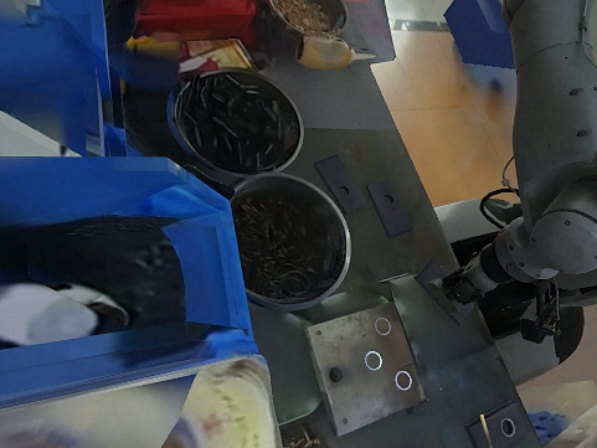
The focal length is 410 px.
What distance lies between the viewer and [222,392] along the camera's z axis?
32.5cm

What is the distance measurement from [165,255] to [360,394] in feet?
1.076

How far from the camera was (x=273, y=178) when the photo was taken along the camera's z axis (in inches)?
23.81

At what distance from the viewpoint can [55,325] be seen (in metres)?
0.354

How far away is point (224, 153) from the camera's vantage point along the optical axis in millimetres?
634

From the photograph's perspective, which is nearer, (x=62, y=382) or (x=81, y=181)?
(x=62, y=382)

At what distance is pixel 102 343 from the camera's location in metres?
0.259

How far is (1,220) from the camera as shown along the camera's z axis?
13.42 inches

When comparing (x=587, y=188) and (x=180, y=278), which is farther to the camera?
(x=587, y=188)

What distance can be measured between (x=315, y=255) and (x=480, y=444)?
1.218ft

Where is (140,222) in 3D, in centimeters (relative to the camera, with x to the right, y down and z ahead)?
(-14.4, 0.0, 39.2)

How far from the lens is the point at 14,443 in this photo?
0.313 meters

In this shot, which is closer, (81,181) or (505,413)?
(81,181)

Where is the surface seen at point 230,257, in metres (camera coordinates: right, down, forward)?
(-0.063, 0.032, 0.389)

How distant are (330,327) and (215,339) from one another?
0.299 metres

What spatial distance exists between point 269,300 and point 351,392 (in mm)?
171

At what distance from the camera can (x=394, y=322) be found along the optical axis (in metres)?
0.610

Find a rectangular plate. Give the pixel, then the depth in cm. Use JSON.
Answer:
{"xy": [432, 266], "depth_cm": 66.0}
